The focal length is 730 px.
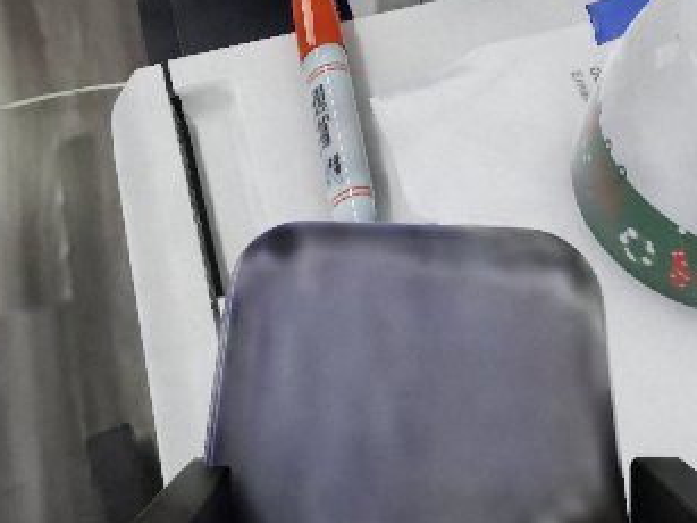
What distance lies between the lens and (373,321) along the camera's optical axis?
0.353ft

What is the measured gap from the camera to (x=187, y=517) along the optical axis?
83mm

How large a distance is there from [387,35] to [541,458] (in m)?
0.269

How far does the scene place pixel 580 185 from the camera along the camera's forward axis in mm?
278

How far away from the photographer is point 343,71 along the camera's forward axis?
30.1 cm

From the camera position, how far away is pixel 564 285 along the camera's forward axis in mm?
108

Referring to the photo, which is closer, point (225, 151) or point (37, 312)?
point (225, 151)

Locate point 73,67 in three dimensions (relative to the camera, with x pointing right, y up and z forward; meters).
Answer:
(-0.595, 0.425, 1.637)

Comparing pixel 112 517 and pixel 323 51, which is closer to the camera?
pixel 323 51

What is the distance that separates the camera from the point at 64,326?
1.367m

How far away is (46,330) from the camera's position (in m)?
1.365

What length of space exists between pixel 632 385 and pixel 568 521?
0.582 feet

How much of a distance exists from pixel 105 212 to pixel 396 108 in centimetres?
125.7

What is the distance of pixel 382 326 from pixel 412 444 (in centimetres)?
1.8

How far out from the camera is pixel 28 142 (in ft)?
5.095

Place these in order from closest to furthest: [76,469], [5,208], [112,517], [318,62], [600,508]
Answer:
[600,508], [318,62], [112,517], [76,469], [5,208]

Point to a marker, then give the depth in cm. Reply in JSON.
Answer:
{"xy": [357, 196], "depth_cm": 27.6}

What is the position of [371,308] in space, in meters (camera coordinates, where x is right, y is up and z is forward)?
(0.004, -0.007, 0.108)
